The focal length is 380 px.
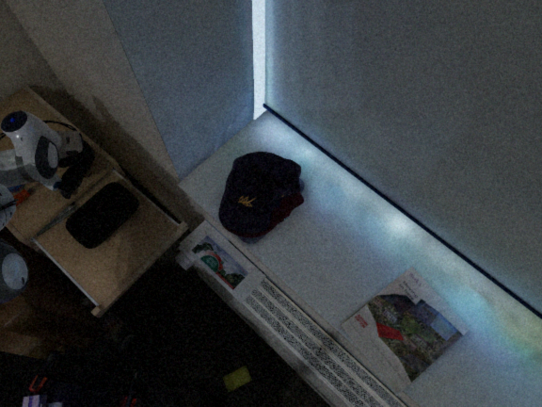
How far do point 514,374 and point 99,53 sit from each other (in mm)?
1315

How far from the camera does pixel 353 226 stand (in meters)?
1.184

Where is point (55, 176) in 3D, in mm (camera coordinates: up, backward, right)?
(78, -1097, -624)

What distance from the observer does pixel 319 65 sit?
0.988m

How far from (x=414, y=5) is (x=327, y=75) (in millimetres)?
319

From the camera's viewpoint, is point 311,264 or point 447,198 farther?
point 311,264

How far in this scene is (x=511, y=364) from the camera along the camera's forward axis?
3.342 ft

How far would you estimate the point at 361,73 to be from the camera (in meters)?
0.900

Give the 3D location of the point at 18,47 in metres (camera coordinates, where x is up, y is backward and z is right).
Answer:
(0.562, -1.362, -0.912)

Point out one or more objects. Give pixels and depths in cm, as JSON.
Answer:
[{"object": "dark blue cap", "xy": [253, 177], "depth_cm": 109.5}, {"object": "printed paper sheet", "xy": [378, 327], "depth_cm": 105.2}, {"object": "black tray", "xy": [90, 219], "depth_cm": 127.0}, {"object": "yellow sponge", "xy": [239, 379], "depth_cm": 168.4}]

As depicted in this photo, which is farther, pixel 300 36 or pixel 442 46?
pixel 300 36

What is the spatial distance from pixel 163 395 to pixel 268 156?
70.8cm

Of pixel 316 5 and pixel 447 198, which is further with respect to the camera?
pixel 447 198

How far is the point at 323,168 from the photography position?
1.273m

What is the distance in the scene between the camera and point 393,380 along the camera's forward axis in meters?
0.996

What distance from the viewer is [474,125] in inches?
30.64

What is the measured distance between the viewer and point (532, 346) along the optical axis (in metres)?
1.038

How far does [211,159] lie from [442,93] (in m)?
0.749
